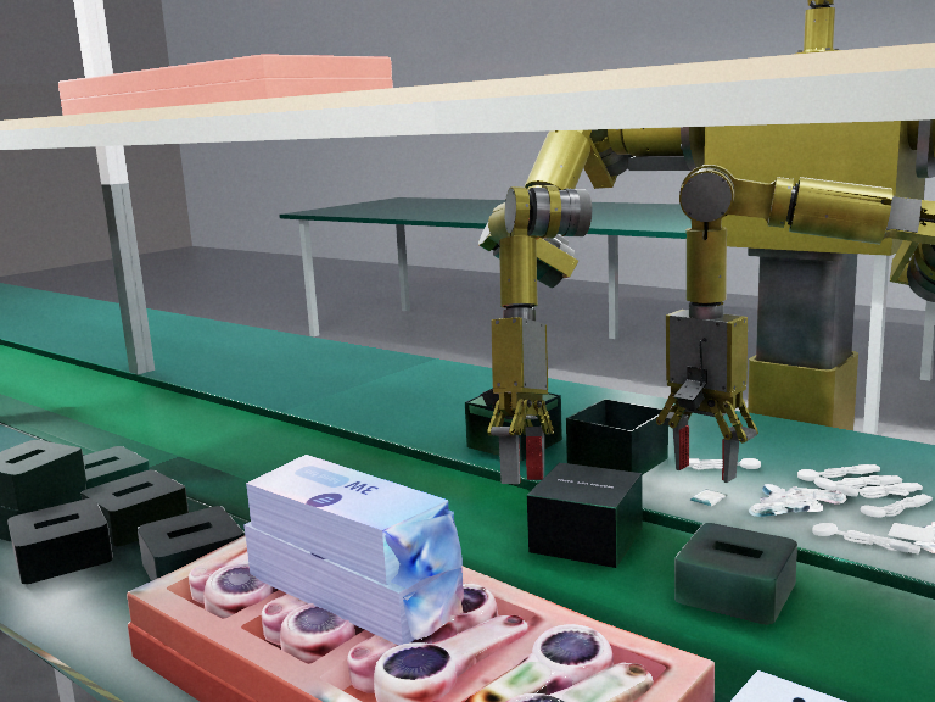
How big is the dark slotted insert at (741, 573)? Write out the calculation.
Real size ≈ 13.6 cm
Opposite edges: (674, 560), (794, 584)
Size in pixels = √((794 − 674)² + (584 − 560)²) = 122 px
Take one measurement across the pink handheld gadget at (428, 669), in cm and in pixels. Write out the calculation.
Real size ≈ 11.3 cm
Opposite edges: (375, 685), (502, 648)
Size in pixels = √((502 − 375)² + (685 − 648)²) = 132 px
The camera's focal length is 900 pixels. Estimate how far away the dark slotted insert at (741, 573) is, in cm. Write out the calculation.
Depth = focal length × real size / size in pixels = 900 × 13.6 / 122 = 100.3 cm
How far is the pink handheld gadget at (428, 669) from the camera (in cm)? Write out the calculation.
Depth = focal length × real size / size in pixels = 900 × 11.3 / 132 = 77.0 cm
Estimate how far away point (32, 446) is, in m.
1.248
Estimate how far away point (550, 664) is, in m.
0.715
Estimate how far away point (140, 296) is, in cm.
190.4
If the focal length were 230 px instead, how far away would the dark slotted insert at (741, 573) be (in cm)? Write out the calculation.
Depth = focal length × real size / size in pixels = 230 × 13.6 / 122 = 25.6 cm
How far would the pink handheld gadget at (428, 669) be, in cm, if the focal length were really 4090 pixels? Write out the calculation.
Depth = focal length × real size / size in pixels = 4090 × 11.3 / 132 = 350.1 cm
